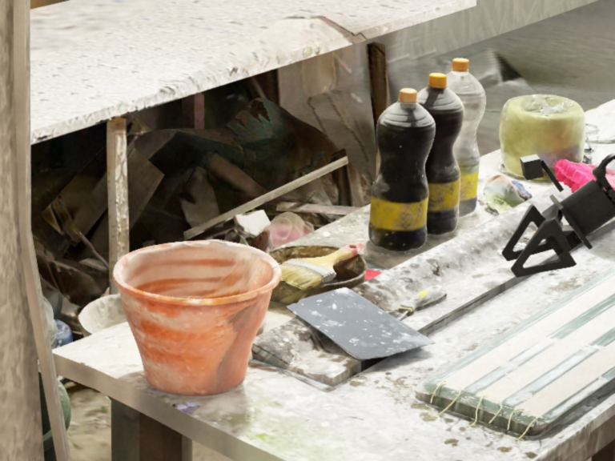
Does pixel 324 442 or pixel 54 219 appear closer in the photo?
pixel 324 442

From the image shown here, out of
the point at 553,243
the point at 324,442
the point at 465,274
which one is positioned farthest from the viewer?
the point at 465,274

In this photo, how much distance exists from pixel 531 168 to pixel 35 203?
262.5cm

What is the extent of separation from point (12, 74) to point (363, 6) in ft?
11.17

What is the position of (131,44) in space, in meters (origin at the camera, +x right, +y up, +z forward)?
(-0.448, 0.474, 4.442)

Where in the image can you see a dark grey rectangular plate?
(353,330)

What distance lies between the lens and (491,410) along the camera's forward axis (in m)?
2.46

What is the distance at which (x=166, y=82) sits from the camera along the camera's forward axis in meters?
4.12

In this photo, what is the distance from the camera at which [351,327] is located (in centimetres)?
270.0

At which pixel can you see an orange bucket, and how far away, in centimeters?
(192,314), 242.1 centimeters

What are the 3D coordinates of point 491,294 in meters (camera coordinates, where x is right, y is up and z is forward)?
(0.305, -0.107, 2.891)

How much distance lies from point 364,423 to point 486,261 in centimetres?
66.1

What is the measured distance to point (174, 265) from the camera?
8.617ft

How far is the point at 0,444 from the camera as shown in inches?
66.38

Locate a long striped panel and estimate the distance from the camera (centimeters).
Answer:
[558,379], 255.9 centimeters

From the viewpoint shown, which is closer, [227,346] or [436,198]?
[227,346]

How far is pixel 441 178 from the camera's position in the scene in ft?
10.29

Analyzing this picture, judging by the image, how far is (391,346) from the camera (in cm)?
265.3

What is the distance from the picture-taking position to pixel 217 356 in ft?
8.12

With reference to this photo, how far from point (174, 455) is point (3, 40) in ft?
4.37
